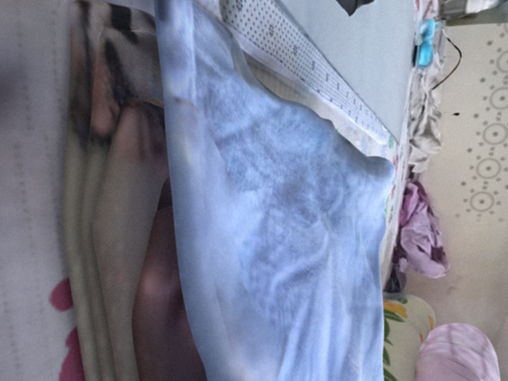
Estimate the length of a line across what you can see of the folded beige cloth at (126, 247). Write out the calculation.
Actual size ≈ 12.3 cm
Endpoints: (115, 367), (140, 99)
Size in pixels = √((140 - 115)² + (367 - 99)²) = 269 px
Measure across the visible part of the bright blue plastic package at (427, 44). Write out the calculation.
Actual size ≈ 16.4 cm
Endpoints: (423, 65), (432, 19)
Size in pixels = √((432 - 423)² + (65 - 19)²) = 47 px
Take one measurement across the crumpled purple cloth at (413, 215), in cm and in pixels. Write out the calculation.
Actual size ≈ 45.9 cm
Endpoints: (407, 179), (425, 275)
Size in pixels = √((425 - 407)² + (275 - 179)²) = 98 px
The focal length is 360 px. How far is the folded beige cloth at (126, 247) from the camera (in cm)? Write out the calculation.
Distance = focal length × actual size / size in pixels = 360 × 12.3 / 269 = 16.5 cm
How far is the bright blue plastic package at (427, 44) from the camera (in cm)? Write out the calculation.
Distance = focal length × actual size / size in pixels = 360 × 16.4 / 47 = 125.6 cm
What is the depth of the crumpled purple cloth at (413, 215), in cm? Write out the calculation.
Distance = focal length × actual size / size in pixels = 360 × 45.9 / 98 = 168.6 cm
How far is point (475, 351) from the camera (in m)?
1.227
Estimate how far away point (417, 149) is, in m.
1.538
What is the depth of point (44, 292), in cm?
16.2
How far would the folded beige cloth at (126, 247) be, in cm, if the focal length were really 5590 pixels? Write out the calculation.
Distance = focal length × actual size / size in pixels = 5590 × 12.3 / 269 = 255.6 cm
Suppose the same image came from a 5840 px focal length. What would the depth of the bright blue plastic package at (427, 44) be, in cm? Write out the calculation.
Distance = focal length × actual size / size in pixels = 5840 × 16.4 / 47 = 2037.8 cm
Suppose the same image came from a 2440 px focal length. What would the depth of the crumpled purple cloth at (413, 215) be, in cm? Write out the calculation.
Distance = focal length × actual size / size in pixels = 2440 × 45.9 / 98 = 1142.8 cm
